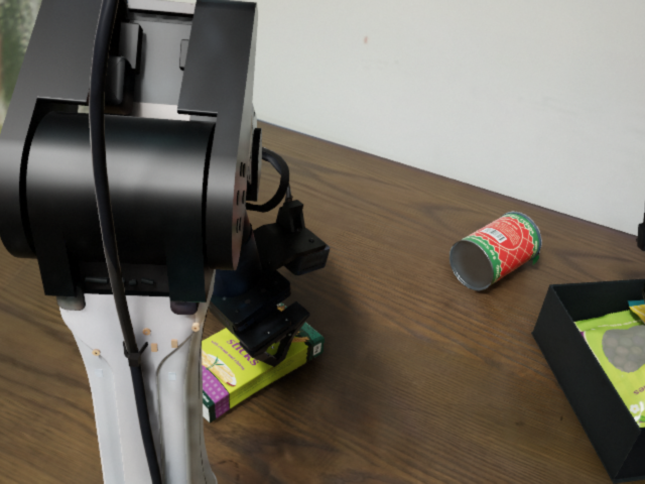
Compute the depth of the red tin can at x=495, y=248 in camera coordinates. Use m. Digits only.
0.837
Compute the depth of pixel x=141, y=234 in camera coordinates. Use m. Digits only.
0.275
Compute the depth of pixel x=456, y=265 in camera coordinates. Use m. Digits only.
0.877
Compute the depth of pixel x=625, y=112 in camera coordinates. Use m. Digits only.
0.941
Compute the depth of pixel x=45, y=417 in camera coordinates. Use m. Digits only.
0.678
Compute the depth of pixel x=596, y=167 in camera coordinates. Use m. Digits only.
1.001
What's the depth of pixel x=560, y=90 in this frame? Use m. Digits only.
0.964
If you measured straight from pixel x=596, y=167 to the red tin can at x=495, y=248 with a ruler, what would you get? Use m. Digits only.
0.275
